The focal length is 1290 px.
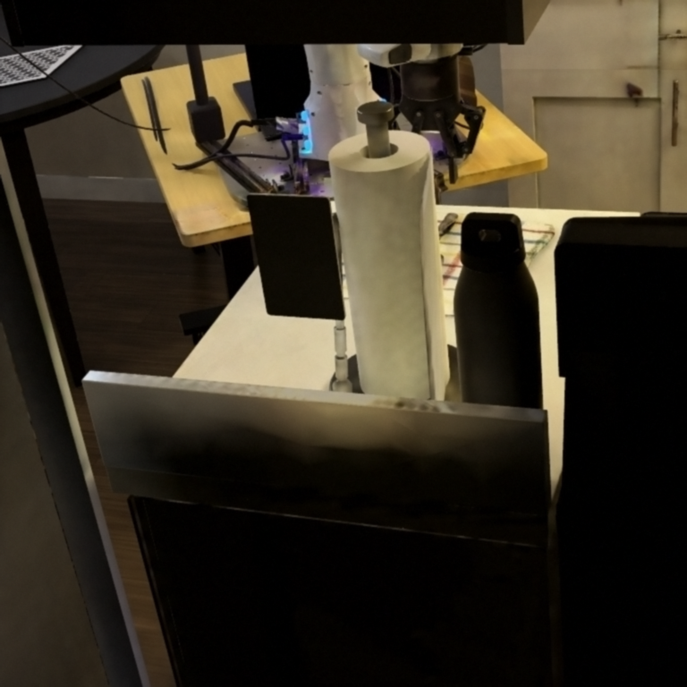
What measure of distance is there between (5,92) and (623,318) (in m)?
2.206

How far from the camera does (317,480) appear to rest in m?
1.310

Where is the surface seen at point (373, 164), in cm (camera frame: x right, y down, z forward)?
(2.9, -17.6, 126.5)

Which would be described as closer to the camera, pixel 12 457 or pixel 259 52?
pixel 12 457

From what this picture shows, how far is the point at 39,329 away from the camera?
4.314ft

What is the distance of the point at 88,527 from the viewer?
1455 millimetres

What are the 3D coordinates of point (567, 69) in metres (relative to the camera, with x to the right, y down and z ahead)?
(0.497, -0.608, 2.857)

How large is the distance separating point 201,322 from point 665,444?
2.193 m

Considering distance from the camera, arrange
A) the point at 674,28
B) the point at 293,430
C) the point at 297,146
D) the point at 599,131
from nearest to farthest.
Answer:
the point at 293,430
the point at 297,146
the point at 674,28
the point at 599,131

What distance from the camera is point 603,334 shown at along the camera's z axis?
1.154 m

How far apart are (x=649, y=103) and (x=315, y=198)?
190.5 centimetres

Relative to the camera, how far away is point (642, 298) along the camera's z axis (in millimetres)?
1122

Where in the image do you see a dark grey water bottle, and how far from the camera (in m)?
(508, 375), 1.226 m

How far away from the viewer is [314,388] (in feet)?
4.846

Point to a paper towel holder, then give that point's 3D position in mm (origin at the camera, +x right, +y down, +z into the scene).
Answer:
[376,131], at (32, -210, 1273)

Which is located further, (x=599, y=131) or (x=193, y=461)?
(x=599, y=131)

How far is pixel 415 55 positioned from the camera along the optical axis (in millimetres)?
1589

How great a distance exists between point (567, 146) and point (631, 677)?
1823 millimetres

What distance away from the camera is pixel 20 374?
1.359 meters
